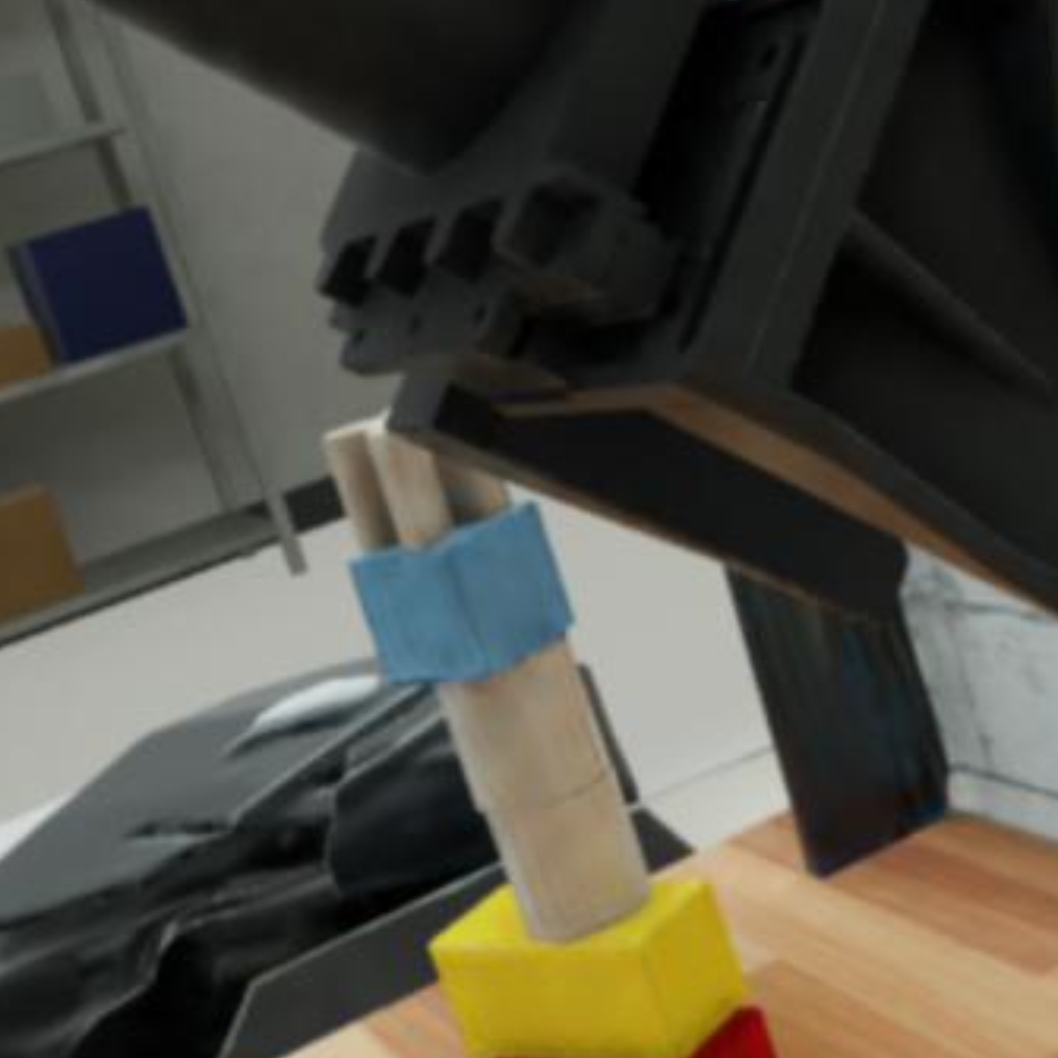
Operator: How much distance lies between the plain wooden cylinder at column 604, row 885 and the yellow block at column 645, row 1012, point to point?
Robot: 2.7 cm.
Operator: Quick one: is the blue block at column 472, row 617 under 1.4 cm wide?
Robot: No.
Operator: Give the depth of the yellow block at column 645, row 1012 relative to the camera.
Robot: 43.2 cm.
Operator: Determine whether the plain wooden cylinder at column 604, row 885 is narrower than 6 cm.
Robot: Yes.
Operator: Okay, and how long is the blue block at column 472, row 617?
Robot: 4.1 cm.
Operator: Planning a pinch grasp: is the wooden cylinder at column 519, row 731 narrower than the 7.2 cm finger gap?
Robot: Yes.
